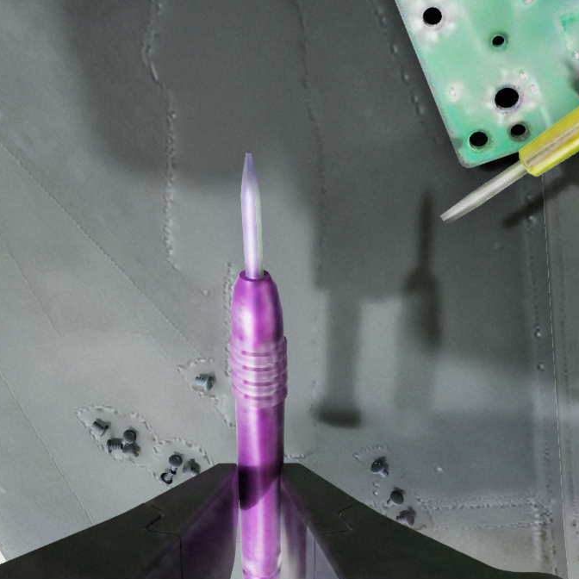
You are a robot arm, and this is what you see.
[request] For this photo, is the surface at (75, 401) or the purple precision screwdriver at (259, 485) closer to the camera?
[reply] The purple precision screwdriver at (259, 485)
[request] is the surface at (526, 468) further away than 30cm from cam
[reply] No
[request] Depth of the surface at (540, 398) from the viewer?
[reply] About 19.9cm
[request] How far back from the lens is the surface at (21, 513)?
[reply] About 28.2cm
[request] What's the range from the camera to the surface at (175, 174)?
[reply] About 18.9cm
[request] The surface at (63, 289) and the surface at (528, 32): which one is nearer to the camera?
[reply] The surface at (528, 32)
